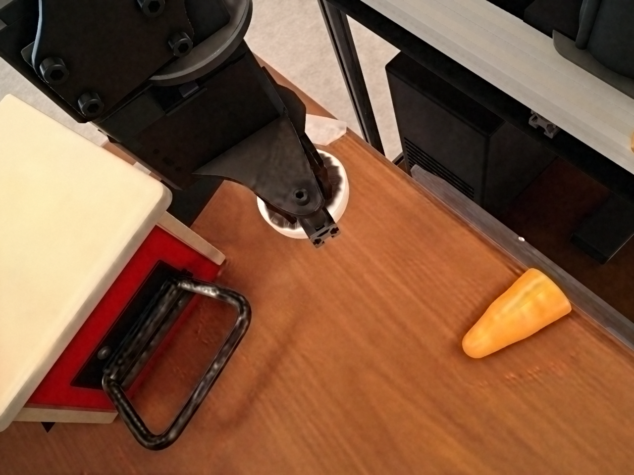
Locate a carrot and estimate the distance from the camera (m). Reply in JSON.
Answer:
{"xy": [542, 296], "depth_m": 0.264}

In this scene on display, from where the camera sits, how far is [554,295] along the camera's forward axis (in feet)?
0.863

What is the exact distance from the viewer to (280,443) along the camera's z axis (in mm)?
302

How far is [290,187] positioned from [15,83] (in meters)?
1.700

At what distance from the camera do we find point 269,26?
4.355 ft

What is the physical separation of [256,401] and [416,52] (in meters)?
0.284

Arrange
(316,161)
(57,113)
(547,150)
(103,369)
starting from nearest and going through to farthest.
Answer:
(316,161) → (103,369) → (547,150) → (57,113)

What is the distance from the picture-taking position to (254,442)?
30.6 centimetres

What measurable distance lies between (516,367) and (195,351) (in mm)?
203

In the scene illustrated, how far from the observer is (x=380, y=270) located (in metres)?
0.324

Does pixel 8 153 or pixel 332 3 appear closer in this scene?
pixel 8 153

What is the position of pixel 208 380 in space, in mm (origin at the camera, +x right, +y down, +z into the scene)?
(-61, 81, 282)

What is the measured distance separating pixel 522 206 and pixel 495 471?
24.26 inches

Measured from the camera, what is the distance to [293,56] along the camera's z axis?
1268 mm

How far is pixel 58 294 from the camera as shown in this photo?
25.7cm

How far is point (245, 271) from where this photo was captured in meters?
0.349

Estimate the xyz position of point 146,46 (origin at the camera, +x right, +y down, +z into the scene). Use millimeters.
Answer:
(-37, -42, 109)

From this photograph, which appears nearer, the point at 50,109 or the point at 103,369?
the point at 103,369
